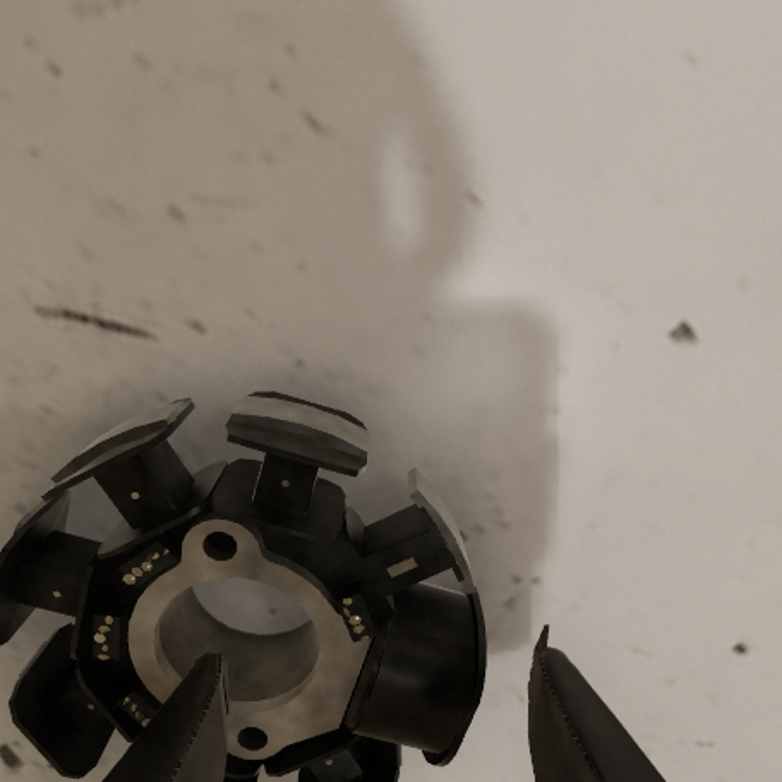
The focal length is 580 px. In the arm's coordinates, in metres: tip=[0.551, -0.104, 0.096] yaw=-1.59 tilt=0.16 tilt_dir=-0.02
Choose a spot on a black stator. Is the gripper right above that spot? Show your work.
Black stator: pixel (360, 599)
Going straight down, the gripper lands at: (380, 645)
Gap right in the image ≈ -0.003 m
Gap up in the image ≈ 0.009 m
Image right, in the arm's axes = (cos(yaw), sin(yaw)) = (cos(-1.59), sin(-1.59)) = (-0.019, -1.000)
Image up, in the arm's axes = (-sin(yaw), cos(yaw)) = (1.000, -0.019)
Move = gap right · image right + gap up · image up = -0.003 · (-0.019, -1.000) + 0.009 · (1.000, -0.019) = (0.009, 0.003) m
Goal = tip + move = (0.551, -0.104) + (0.009, 0.003) = (0.560, -0.101) m
Length of the move = √(0.009² + 0.003²) = 0.009 m
Lined up (within 0.02 m)? 0.009 < 0.02, so yes
